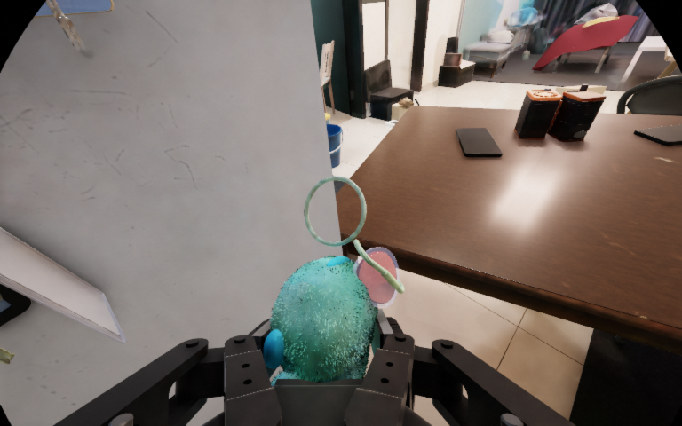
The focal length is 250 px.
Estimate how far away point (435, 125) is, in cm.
77.5
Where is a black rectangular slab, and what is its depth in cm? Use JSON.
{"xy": [477, 139], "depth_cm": 64.5}
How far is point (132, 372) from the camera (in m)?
0.238
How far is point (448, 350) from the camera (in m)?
0.101
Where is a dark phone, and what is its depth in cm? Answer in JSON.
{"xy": [676, 133], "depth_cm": 57.3}
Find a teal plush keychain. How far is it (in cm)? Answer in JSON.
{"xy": [325, 330], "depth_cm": 10.9}
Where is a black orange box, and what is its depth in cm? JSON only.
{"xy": [543, 113], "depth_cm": 59.6}
